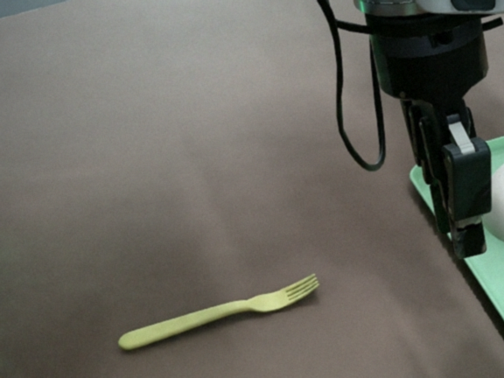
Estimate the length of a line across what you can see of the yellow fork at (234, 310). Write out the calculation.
Actual span ≈ 16.0 cm
Endpoints: (119, 347), (319, 284)
Apparent span = √((319 - 119)² + (347 - 284)²) = 210 px
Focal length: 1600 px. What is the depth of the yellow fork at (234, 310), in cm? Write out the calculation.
Distance = focal length × actual span / apparent span = 1600 × 16.0 / 210 = 121.9 cm
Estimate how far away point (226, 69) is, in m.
1.758
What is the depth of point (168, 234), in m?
1.402
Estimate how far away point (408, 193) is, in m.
1.380
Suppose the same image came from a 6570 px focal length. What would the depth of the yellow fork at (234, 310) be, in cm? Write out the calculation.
Distance = focal length × actual span / apparent span = 6570 × 16.0 / 210 = 500.6 cm
